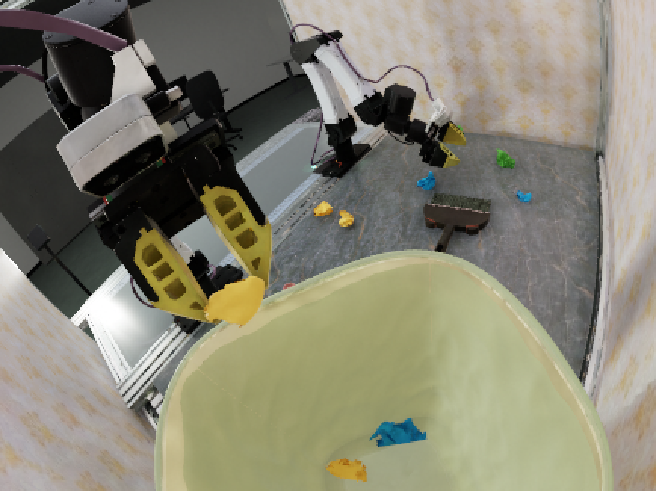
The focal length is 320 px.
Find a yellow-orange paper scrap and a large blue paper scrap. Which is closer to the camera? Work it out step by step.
Yellow-orange paper scrap: pixel (241, 311), depth: about 16.2 cm
Large blue paper scrap: pixel (393, 431), depth: about 35.3 cm
Compare the depths: 16.2 < 35.3
Closer to the camera: yellow-orange paper scrap
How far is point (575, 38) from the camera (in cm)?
49.9
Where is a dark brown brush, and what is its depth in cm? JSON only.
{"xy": [472, 218], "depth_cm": 61.3}
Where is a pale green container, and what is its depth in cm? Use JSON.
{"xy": [442, 475], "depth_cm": 32.6}
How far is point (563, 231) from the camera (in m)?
0.515
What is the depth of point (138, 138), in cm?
10.6
